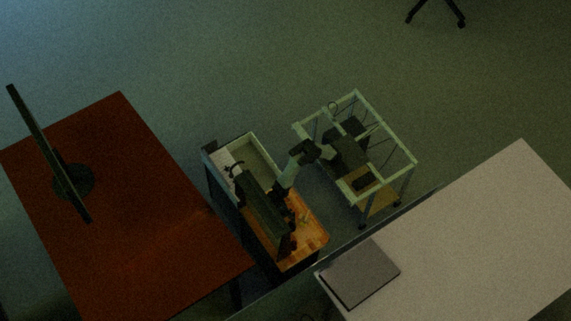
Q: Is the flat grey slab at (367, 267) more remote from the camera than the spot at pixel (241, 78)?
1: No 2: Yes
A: 1
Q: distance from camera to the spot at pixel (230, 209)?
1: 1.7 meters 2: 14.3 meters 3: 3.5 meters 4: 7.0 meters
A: 3
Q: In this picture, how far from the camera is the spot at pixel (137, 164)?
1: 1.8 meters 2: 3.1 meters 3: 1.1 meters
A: 2
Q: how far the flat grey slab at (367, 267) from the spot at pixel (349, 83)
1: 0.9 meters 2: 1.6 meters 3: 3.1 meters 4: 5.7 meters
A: 2
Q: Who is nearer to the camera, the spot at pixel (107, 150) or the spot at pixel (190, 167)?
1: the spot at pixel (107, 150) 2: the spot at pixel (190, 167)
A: 1
